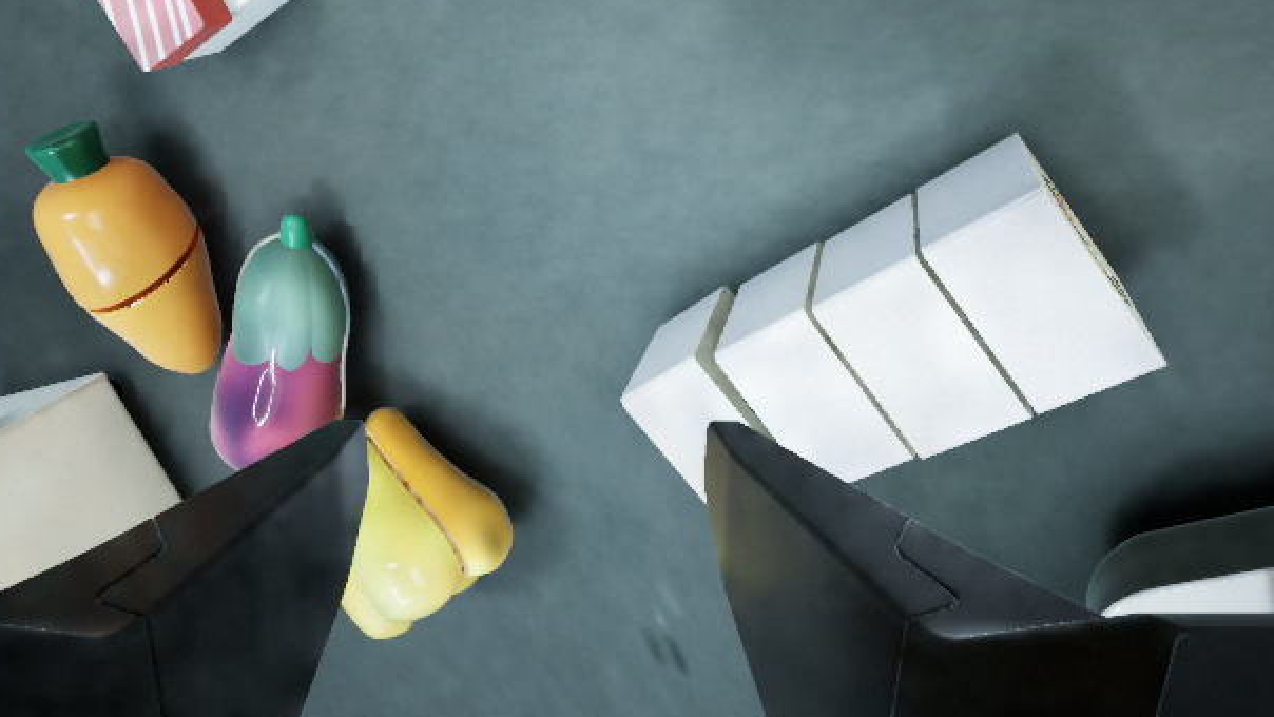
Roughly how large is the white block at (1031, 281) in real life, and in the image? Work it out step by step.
Actual span ≈ 4.9 cm
Edges: (952, 168), (1104, 387)
Apparent span = √((1104 - 952)² + (387 - 168)²) = 267 px
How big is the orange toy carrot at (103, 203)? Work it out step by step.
Actual span ≈ 5.0 cm
Edges: (62, 126), (147, 286)
Apparent span = √((147 - 62)² + (286 - 126)²) = 181 px
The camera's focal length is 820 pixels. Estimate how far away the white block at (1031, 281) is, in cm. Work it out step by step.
Distance = focal length × actual span / apparent span = 820 × 4.9 / 267 = 15.0 cm
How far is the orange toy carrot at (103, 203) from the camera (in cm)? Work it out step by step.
Distance = focal length × actual span / apparent span = 820 × 5.0 / 181 = 22.7 cm
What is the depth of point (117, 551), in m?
0.071
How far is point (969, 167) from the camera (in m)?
0.164
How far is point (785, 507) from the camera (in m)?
0.081
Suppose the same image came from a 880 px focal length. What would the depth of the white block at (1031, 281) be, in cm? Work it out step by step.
Distance = focal length × actual span / apparent span = 880 × 4.9 / 267 = 16.1 cm
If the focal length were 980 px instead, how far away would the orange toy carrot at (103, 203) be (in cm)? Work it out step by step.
Distance = focal length × actual span / apparent span = 980 × 5.0 / 181 = 27.1 cm
